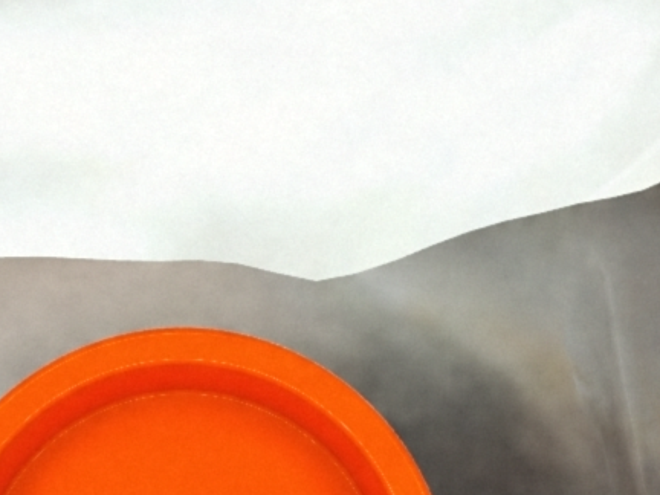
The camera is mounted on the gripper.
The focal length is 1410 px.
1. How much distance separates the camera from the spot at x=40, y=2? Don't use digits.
One hundred eleven millimetres.
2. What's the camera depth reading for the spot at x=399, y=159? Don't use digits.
One hundred twenty millimetres.
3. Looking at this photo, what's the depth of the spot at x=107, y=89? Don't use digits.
One hundred fourteen millimetres.
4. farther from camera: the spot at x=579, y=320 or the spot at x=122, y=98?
The spot at x=579, y=320.
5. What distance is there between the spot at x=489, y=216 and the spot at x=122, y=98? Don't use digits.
Thirty-three millimetres.
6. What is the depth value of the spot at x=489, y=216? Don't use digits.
One hundred twenty-one millimetres.
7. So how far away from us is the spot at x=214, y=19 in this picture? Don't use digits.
One hundred fifteen millimetres.
